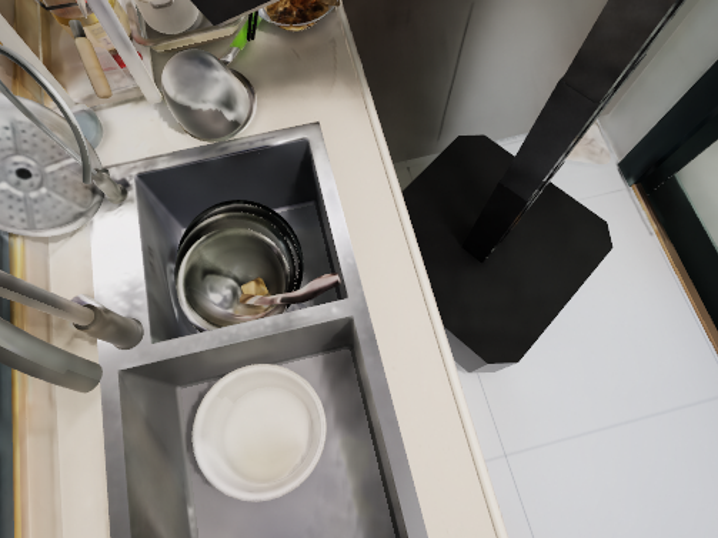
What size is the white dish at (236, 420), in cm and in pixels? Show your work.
Real span ≈ 22.5 cm
Opposite edges: (210, 482), (308, 384)
Span in pixels = √((308 - 210)² + (482 - 384)²) = 139 px
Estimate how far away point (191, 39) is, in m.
0.77
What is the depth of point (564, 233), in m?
1.28
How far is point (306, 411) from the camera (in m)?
0.77
